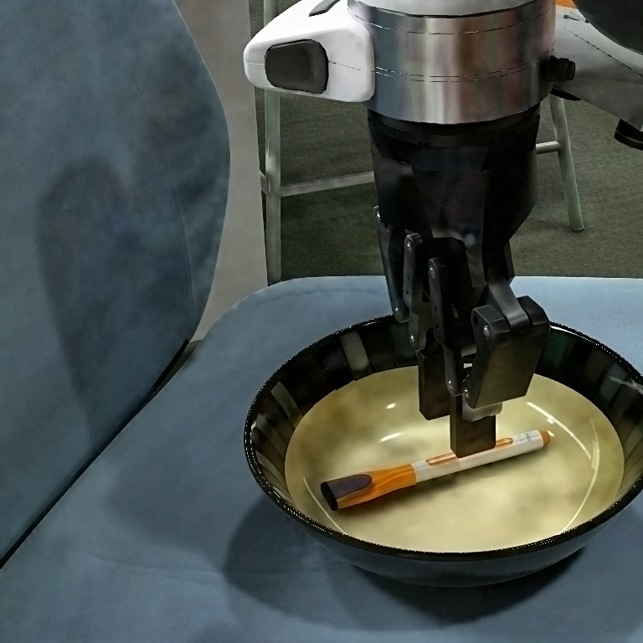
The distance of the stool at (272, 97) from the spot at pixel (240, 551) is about 141.1 centimetres.
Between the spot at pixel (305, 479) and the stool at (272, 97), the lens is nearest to the spot at pixel (305, 479).
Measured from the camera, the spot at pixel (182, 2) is 167.6 centimetres away.
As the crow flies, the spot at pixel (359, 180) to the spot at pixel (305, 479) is 145.3 centimetres.
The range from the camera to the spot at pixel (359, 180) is 219.0 centimetres.
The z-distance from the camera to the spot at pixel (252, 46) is 66.1 centimetres.
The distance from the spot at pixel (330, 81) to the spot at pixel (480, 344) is 13.1 centimetres.
